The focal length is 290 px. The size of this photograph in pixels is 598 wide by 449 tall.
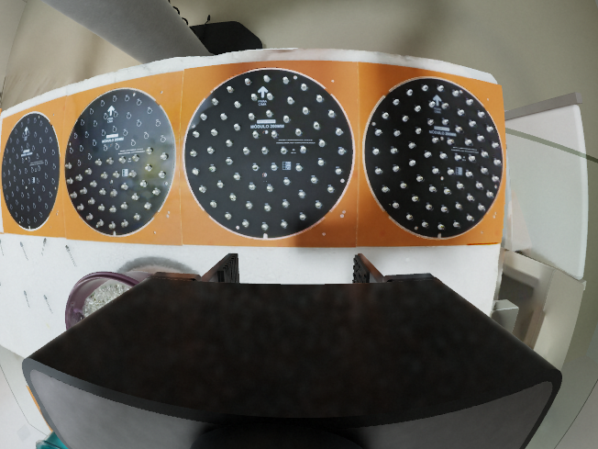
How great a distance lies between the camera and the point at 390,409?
4.4 centimetres

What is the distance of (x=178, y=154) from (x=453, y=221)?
1.077 ft

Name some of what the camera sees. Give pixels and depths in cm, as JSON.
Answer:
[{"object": "black board", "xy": [116, 154], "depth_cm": 30.0}]

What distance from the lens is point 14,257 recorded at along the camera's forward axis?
0.332 metres

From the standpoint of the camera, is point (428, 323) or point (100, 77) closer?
point (428, 323)

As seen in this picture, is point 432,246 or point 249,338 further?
point 432,246

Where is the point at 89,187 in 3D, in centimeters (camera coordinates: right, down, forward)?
(-27.8, -4.6, 30.7)

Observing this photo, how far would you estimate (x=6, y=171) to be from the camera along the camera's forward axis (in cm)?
30.6

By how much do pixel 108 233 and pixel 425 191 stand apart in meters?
0.393

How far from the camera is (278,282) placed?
322 mm

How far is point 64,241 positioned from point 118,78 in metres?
0.245

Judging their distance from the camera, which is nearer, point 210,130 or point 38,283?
point 210,130

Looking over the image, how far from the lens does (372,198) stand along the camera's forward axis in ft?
0.990

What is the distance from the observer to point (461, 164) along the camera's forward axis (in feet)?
0.963

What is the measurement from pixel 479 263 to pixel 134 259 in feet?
1.447

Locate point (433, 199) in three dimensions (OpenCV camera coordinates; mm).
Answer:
(153, -27, 300)

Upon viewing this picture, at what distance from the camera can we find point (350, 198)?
0.303m

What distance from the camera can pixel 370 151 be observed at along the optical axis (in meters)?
0.294
